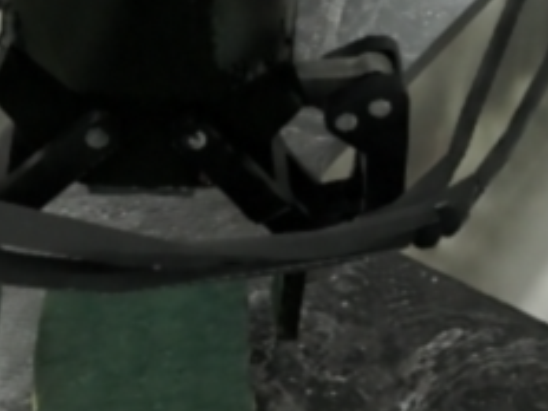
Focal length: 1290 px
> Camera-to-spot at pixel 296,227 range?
~0.376 m
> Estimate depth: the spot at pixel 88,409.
~0.405 m
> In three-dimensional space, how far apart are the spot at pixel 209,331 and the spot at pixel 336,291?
~0.068 m
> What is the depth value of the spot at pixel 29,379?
~0.437 m
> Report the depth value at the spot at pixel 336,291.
~0.479 m
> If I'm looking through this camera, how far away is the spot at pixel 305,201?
~0.389 m
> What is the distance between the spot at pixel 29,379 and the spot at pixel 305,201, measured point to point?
~0.117 m
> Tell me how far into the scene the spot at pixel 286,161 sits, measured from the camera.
~0.389 m
